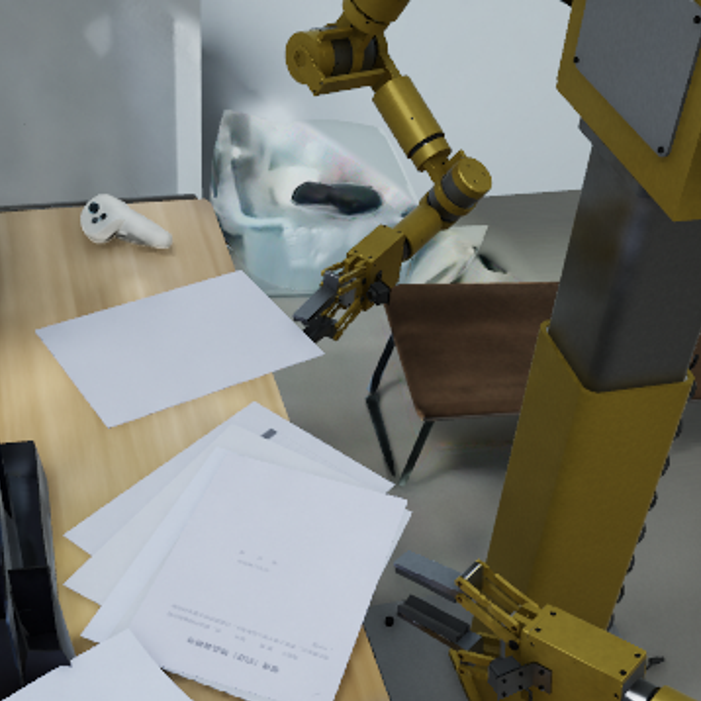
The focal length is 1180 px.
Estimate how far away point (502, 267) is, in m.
3.031
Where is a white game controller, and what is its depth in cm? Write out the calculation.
Pixel: (100, 228)
Endpoints: (80, 216), (156, 223)
Size in pixels = sqrt((156 - 80)^2 + (223 - 216)^2) = 76 px
Physical size: about 10.9 cm
Depth = focal length * physical size / size in pixels = 1180 * 10.9 / 76 = 169.2 cm
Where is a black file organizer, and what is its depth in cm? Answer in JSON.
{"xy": [16, 559], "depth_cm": 117.9}
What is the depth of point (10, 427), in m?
1.347
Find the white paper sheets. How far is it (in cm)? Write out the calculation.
Pixel: (288, 629)
Endpoints: (176, 543), (366, 613)
Size in pixels = sqrt((366 - 176)^2 + (613 - 543)^2) = 202 px
Physical size: about 21.1 cm
Depth = focal length * physical size / size in pixels = 1180 * 21.1 / 202 = 123.3 cm
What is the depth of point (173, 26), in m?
2.543
